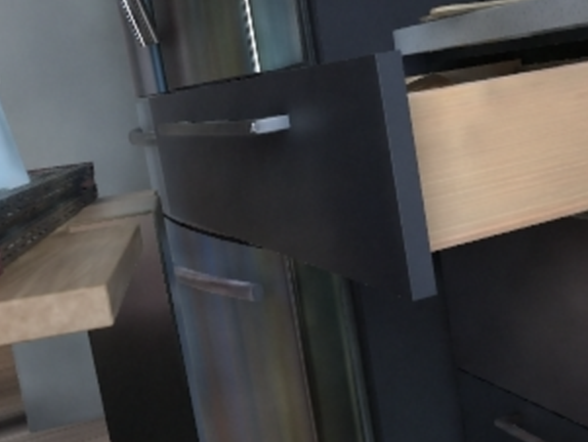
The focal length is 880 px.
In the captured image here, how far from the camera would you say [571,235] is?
0.996m

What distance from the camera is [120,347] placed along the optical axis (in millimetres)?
673

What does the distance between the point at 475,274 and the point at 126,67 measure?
1486mm

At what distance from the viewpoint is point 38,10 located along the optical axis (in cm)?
237.8

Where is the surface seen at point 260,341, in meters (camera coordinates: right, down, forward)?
(-0.052, 0.191, 1.411)

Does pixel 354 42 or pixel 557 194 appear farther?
pixel 354 42

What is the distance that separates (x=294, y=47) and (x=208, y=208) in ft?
1.177

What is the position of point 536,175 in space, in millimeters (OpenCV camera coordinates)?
(167, -32, 596)

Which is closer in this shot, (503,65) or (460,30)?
(460,30)

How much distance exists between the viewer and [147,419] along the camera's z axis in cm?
68.3

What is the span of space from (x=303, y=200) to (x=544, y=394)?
58.4cm

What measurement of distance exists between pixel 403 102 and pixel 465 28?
0.592 m

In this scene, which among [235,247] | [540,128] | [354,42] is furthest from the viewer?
[235,247]

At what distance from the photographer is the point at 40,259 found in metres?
0.535

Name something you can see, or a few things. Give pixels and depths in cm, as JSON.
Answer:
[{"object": "open kitchen drawer", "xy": [333, 137], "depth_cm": 61.0}]

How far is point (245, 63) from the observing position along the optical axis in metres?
1.245

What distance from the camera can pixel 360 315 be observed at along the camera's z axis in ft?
4.222

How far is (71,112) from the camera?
2424 millimetres
